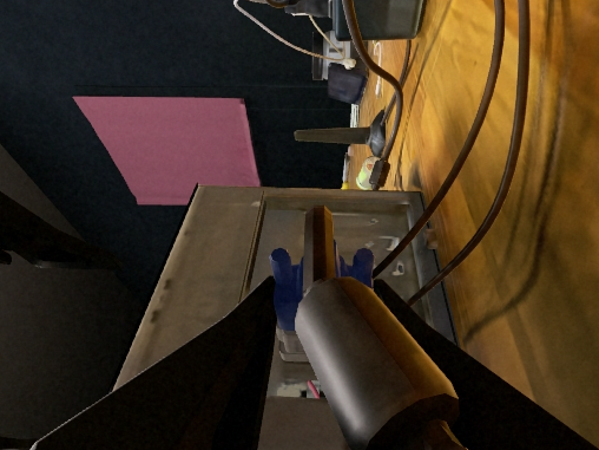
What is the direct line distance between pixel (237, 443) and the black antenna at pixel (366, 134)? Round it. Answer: 41 centimetres
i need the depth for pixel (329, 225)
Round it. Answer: 8 centimetres
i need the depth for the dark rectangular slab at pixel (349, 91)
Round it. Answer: 69 centimetres
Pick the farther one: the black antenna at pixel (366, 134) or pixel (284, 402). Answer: the black antenna at pixel (366, 134)
